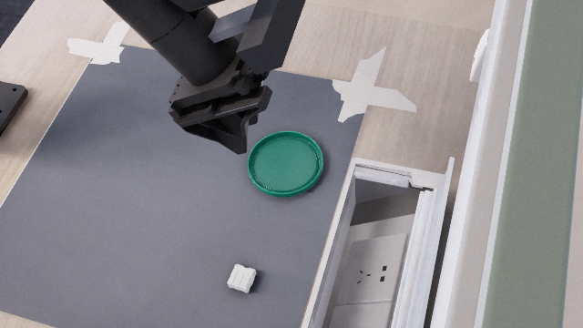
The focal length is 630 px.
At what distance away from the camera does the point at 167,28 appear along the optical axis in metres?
0.487

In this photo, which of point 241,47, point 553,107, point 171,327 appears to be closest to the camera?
point 553,107

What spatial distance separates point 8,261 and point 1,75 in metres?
0.308

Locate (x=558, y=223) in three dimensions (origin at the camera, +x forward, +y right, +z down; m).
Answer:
(0.213, 0.091, 0.020)

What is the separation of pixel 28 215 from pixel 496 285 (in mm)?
672

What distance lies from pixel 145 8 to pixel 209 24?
0.054 m

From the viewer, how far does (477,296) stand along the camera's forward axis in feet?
0.764

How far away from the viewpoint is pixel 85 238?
0.729 metres

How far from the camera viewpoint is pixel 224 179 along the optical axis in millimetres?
755

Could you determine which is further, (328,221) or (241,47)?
(328,221)

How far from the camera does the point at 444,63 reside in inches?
32.41

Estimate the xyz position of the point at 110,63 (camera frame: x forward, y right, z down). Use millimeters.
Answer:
(885, -256, -142)

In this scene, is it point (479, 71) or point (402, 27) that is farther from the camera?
point (402, 27)

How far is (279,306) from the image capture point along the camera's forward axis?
2.160 ft

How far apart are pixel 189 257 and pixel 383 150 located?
26.2 centimetres

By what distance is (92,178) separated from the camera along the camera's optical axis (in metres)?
0.776

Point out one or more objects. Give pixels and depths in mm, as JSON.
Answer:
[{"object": "round green tray", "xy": [284, 152], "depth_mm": 763}, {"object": "white terminal block", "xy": [246, 280], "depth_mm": 665}]

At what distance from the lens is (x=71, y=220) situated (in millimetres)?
744
